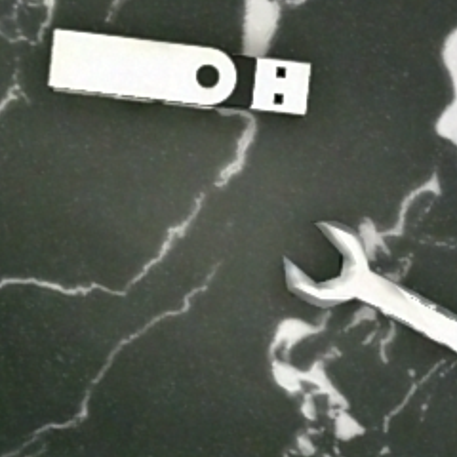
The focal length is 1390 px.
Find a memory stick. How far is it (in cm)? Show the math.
Location: (225, 73)
Endpoints: (51, 59), (308, 90)
Apparent size = sqrt((308 - 51)^2 + (90 - 59)^2) = 259 px
Real size ≈ 5.7 cm
Distance = focal length * real size / apparent size = 1390 * 5.7 / 259 = 30.6 cm
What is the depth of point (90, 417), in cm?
31.7
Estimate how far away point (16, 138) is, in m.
0.315
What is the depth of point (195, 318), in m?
0.318
